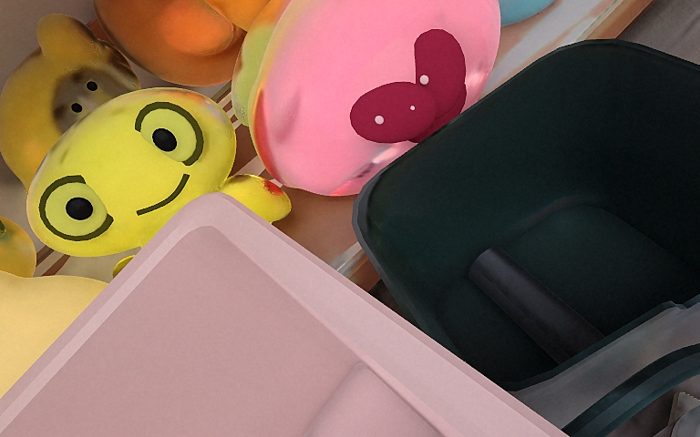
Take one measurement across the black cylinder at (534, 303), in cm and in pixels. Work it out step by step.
Real span ~ 3.0 cm
Opposite edges: (517, 324), (548, 288)
Span in the image = sqrt((548 - 517)**2 + (324 - 288)**2) = 48 px
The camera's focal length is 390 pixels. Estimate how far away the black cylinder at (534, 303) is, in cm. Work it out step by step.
Depth = focal length * real span / span in the image = 390 * 3.0 / 48 = 24.4 cm
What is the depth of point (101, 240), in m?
0.26
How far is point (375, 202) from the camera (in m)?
0.21
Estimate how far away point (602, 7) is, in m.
0.31
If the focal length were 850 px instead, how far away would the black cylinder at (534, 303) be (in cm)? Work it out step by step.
Depth = focal length * real span / span in the image = 850 * 3.0 / 48 = 53.1 cm
